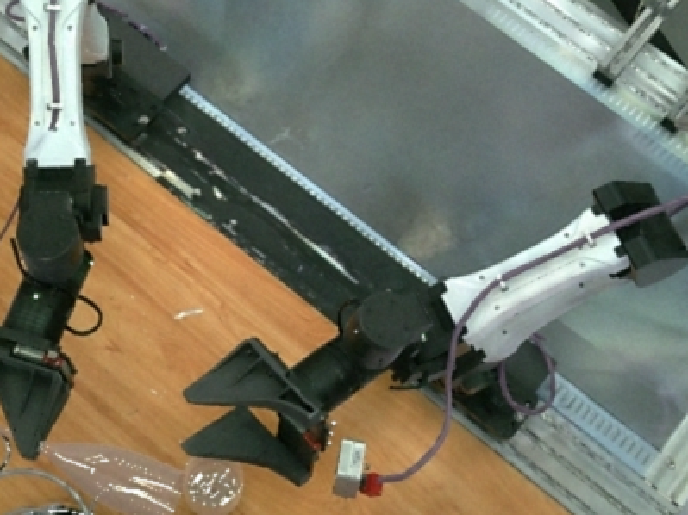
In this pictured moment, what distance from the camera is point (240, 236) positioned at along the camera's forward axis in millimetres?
1632

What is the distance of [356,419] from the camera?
1.56m

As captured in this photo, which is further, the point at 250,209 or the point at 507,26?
the point at 507,26

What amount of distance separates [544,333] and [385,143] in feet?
1.07

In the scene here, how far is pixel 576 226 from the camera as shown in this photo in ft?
4.10

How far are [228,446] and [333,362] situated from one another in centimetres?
13.4

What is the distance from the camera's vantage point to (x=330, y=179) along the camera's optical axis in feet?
5.48

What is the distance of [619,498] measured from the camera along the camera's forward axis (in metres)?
1.56

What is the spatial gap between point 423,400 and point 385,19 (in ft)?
1.78

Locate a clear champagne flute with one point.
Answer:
[99,467]

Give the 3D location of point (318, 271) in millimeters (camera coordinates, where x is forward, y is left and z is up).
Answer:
(1626, 33, -18)

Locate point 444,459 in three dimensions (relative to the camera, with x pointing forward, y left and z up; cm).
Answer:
(155.9, -12.2, -24.6)

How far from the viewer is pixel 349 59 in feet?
5.70

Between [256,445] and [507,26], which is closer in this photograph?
[256,445]

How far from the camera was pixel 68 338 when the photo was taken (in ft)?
5.13

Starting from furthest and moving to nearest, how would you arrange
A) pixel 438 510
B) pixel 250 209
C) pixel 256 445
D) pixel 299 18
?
1. pixel 299 18
2. pixel 250 209
3. pixel 438 510
4. pixel 256 445

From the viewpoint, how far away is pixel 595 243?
1.24 m

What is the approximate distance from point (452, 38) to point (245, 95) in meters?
0.30
